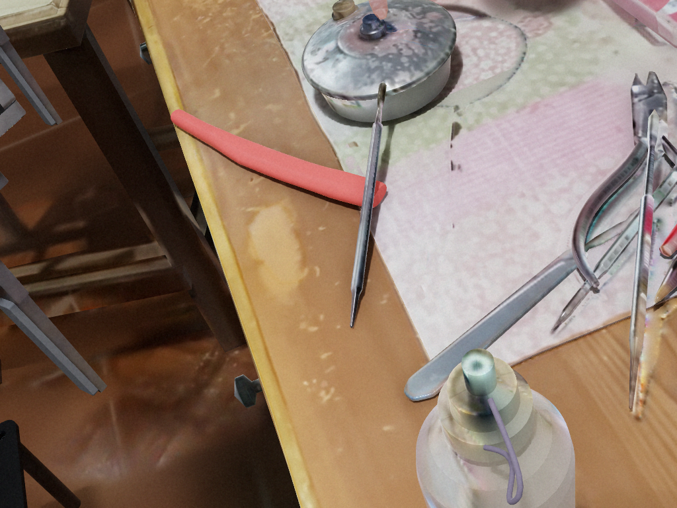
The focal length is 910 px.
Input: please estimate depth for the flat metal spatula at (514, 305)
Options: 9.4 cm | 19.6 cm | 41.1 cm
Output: 41.1 cm
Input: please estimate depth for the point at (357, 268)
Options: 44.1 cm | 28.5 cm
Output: 44.1 cm
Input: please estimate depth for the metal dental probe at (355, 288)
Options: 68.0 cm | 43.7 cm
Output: 43.7 cm
